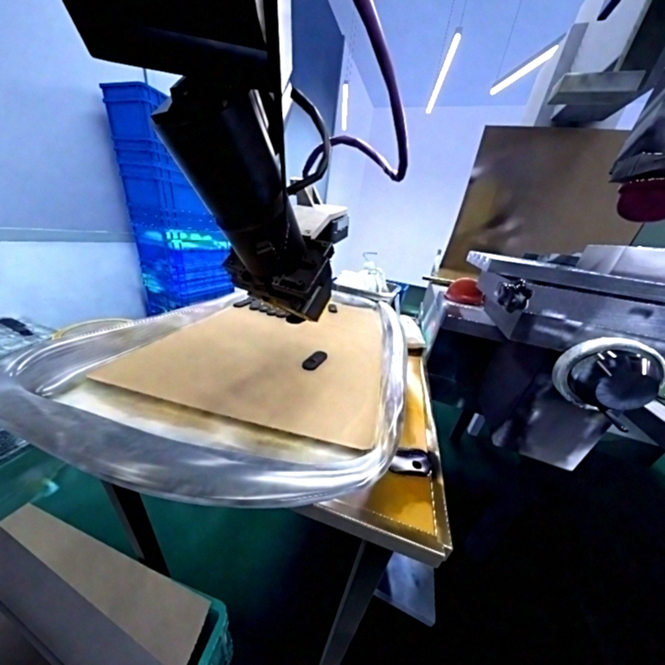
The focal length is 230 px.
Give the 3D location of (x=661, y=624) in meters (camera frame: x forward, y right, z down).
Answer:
(0.684, 0.984, 0.875)

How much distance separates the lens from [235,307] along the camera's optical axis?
0.451 meters

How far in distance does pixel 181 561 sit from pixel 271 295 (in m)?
0.940

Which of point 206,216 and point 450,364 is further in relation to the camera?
point 206,216

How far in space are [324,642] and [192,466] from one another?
0.822 meters

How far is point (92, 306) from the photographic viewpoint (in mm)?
1221

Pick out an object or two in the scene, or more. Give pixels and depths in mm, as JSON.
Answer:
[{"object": "blue crate", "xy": [184, 256], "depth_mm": 1284}, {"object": "brown cardboard sheet", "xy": [222, 365], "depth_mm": 279}, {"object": "wash bottle", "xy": [370, 275], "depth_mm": 632}]

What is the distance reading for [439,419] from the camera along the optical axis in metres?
1.352

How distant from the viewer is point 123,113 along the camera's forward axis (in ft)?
3.329

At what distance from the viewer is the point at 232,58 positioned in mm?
98

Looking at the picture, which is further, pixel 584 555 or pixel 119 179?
pixel 119 179

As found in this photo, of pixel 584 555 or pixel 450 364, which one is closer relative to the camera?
pixel 450 364

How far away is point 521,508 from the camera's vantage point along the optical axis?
63.3 cm

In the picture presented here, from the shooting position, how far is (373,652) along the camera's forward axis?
574mm

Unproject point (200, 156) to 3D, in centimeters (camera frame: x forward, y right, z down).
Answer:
(11.7, -6.8, -9.1)

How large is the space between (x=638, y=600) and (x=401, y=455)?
1241 millimetres

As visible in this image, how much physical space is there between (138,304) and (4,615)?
1833 mm

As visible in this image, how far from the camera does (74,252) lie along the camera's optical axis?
1.106 metres
